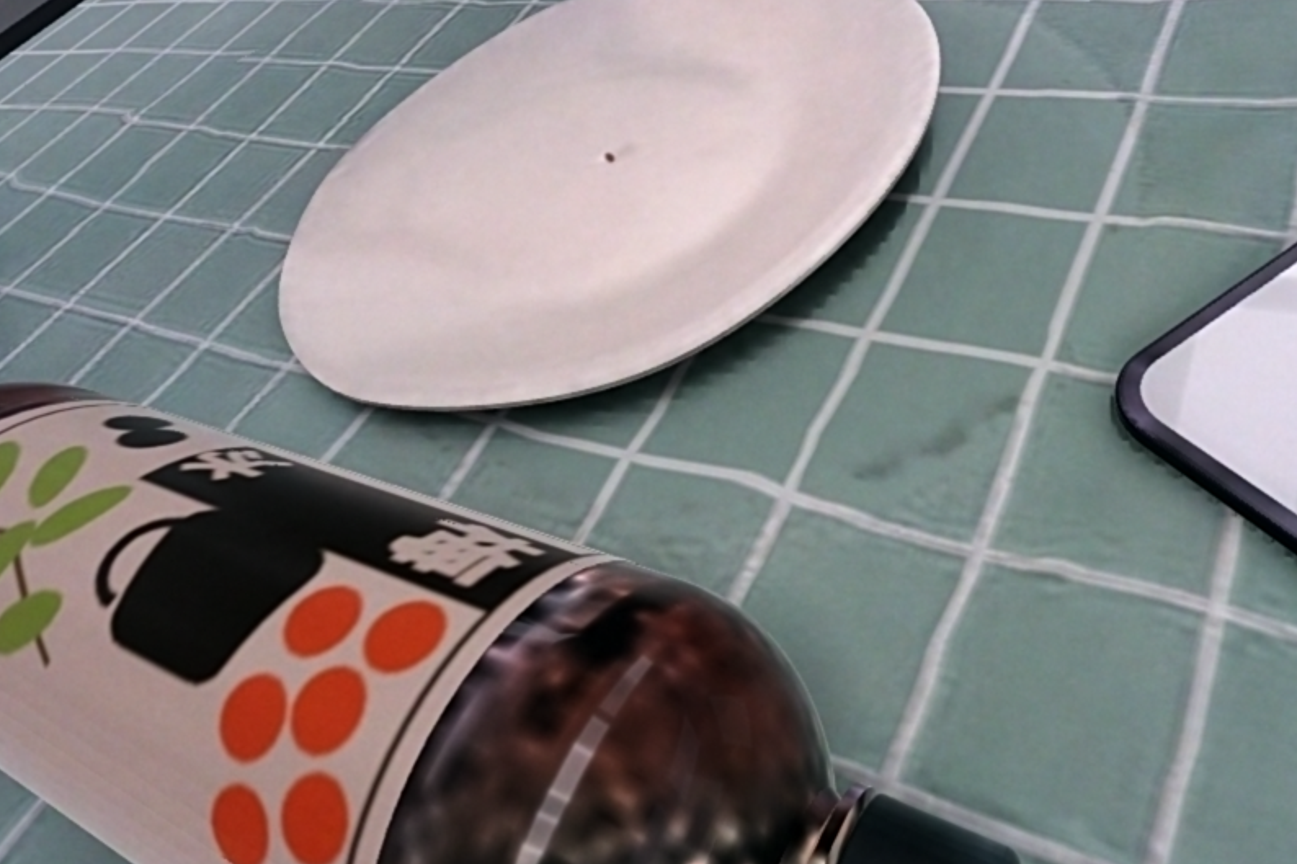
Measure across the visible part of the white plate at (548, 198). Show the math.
True size ≈ 19.4 cm
Edges: (301, 362), (921, 8)
Size in pixels = √((921 - 301)² + (362 - 8)²) = 714 px
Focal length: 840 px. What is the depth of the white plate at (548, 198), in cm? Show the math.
Depth = focal length · true size / size in pixels = 840 · 19.4 / 714 = 22.8 cm
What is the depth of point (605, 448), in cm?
18.8
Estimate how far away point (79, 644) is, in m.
0.10
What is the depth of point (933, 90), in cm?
20.6
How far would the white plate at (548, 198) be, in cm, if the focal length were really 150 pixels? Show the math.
Depth = focal length · true size / size in pixels = 150 · 19.4 / 714 = 4.1 cm
